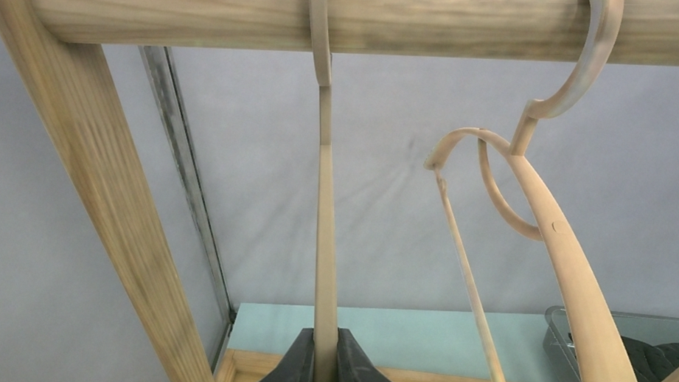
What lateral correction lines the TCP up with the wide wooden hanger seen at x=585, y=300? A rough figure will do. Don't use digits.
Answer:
right: ten centimetres
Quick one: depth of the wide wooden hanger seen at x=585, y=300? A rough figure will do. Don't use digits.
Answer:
eleven centimetres
